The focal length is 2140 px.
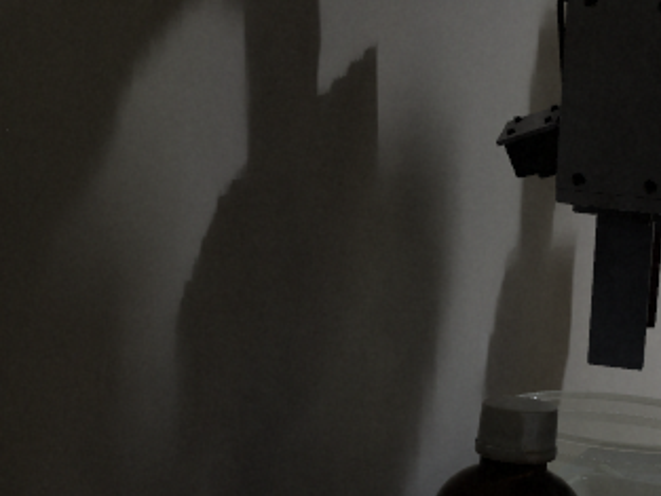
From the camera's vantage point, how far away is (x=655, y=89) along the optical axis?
765 mm

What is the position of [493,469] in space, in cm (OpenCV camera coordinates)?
(5.6, 7.6, 73.8)

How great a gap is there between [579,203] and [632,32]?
69mm

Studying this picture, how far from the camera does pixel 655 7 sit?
75.4 cm

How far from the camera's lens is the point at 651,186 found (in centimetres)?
77.8

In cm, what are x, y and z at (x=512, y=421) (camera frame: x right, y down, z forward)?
(6.2, 5.9, 73.2)

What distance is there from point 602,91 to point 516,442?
133 mm

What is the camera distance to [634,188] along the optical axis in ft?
2.56

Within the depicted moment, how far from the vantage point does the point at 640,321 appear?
85.3cm

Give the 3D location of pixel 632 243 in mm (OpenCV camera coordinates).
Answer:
(119, -2, 840)

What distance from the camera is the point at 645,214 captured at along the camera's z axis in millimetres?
784

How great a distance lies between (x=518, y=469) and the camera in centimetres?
73.5

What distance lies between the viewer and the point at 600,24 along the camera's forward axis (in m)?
0.76

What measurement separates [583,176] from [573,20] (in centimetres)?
6.0

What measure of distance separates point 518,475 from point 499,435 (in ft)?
0.05

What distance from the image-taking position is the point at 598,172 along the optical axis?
2.563 feet
